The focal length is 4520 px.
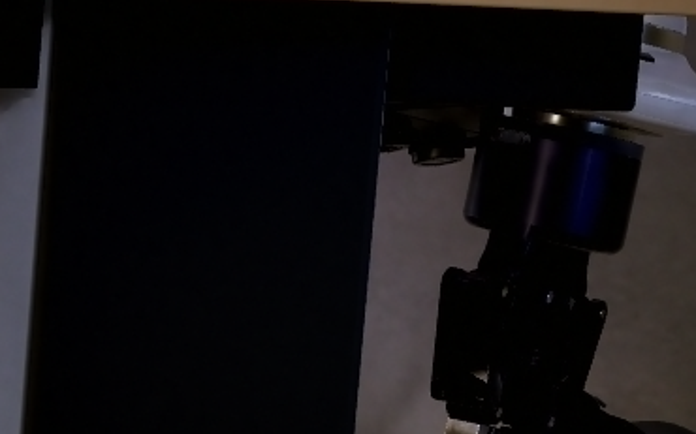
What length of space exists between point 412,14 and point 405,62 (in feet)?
0.04

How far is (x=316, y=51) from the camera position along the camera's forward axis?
3.581 ft

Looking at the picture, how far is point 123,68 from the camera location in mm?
1078

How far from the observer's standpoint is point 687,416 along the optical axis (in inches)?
93.78

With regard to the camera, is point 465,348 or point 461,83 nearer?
point 461,83

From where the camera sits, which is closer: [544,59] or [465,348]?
[544,59]

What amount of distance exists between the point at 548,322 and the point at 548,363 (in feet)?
0.10

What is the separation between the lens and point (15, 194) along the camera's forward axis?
1.10 meters

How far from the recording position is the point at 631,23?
1.12 metres

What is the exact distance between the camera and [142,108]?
42.56 inches

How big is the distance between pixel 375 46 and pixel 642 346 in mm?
1303

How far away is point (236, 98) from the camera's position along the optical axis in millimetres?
1088

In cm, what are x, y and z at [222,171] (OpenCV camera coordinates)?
(-3.0, -1.1, 109.0)

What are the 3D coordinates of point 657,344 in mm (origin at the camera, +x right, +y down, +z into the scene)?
(163, 67, 2382)

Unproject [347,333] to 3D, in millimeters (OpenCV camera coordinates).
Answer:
(0, 29, 1108)

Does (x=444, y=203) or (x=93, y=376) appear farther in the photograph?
(x=444, y=203)

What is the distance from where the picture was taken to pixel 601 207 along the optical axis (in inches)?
78.86

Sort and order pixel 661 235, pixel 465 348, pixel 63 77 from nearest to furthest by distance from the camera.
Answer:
pixel 63 77, pixel 465 348, pixel 661 235

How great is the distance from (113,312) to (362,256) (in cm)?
6.4

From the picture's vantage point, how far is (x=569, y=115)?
2.00 metres

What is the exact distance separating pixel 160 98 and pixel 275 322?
6.4 centimetres

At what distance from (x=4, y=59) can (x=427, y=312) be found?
1.35m

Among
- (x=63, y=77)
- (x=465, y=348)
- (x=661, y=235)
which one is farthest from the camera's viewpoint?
(x=661, y=235)
